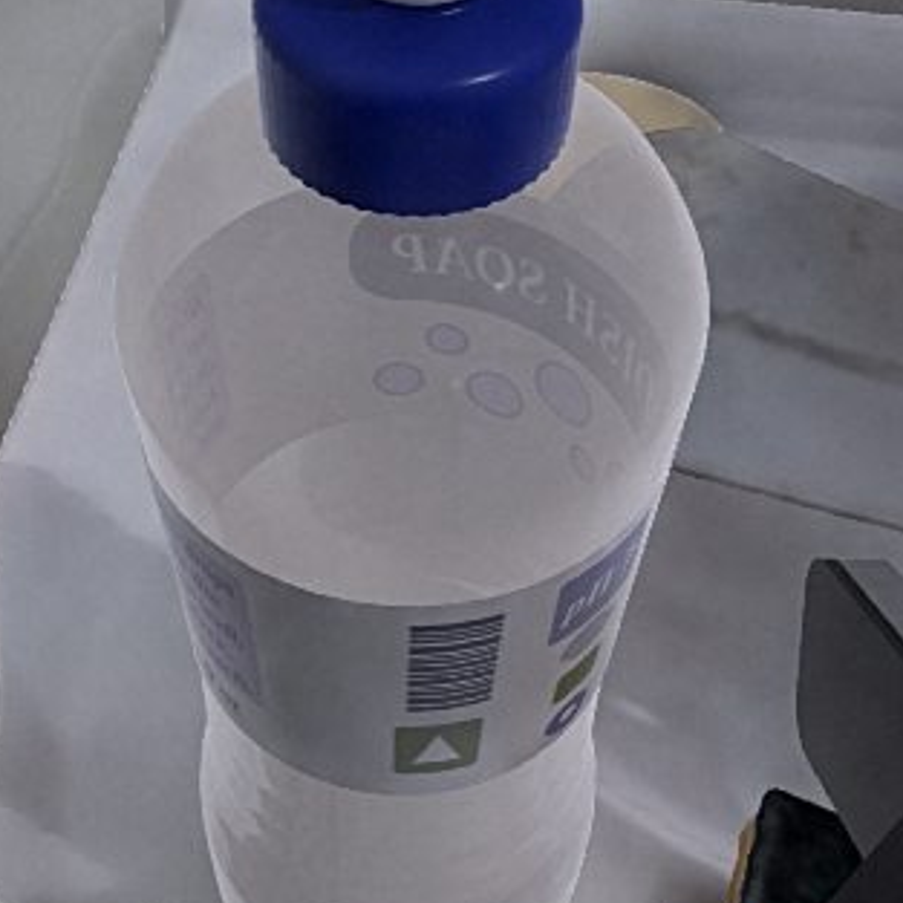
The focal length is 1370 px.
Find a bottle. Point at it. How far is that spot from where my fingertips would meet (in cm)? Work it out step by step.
Where the fingertips would meet: pixel (397, 616), depth: about 15.0 cm
Bottle: pixel (425, 569), depth: about 12.1 cm
Forward = object depth - fingertip depth = 12.1 - 15.0 = -2.9 cm
Right of the fingertips: about 0.2 cm
Down from the fingertips: about -1.0 cm
Straight-line distance = sqrt(forward^2 + right^2 + down^2) = sqrt((-2.9)^2 + 0.2^2 + (-1.0)^2) = 3.1 cm
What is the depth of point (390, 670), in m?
0.136
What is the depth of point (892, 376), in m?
0.241
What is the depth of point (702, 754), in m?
0.320
